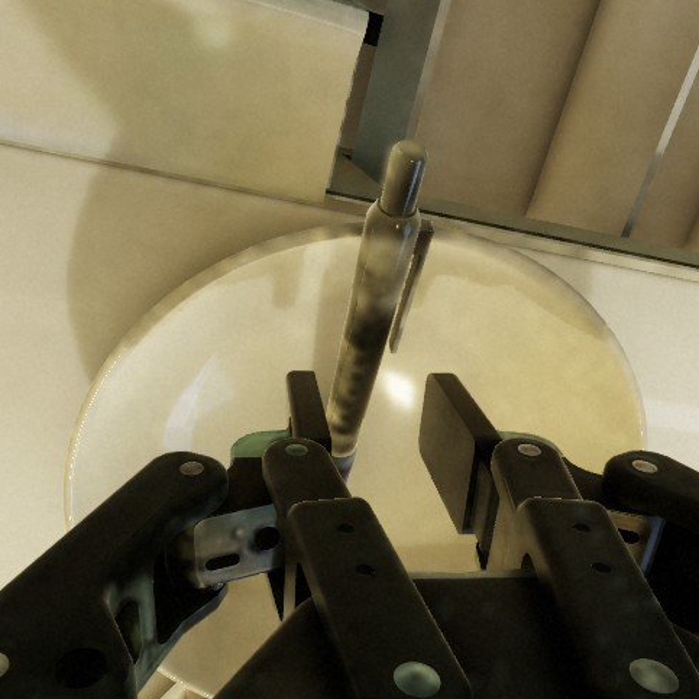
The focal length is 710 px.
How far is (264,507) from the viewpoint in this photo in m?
0.117

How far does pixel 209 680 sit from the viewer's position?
0.189 m

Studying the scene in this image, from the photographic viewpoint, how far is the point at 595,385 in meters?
0.183

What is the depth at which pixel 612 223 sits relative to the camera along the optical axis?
0.268 meters

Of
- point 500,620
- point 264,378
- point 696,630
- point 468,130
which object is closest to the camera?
point 500,620

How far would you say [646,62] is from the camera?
269 millimetres

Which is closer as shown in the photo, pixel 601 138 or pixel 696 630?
pixel 696 630

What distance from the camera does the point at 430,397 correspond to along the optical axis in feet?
0.551

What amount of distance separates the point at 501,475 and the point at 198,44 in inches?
4.98

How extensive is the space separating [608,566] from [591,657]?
0.017 meters

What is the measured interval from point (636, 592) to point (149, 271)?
14.9 cm

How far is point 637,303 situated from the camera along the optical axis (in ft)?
0.731

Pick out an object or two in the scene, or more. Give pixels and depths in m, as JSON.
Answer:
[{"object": "pen", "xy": [394, 219], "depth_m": 0.133}]

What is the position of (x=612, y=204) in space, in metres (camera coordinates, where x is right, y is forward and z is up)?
(0.093, 0.270, 0.050)

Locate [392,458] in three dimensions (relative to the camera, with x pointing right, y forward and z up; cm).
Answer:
(1.4, 22.7, -3.5)

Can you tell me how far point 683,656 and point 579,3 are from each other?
0.291 meters

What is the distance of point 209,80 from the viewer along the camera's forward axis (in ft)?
0.593

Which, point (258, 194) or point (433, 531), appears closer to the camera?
point (258, 194)
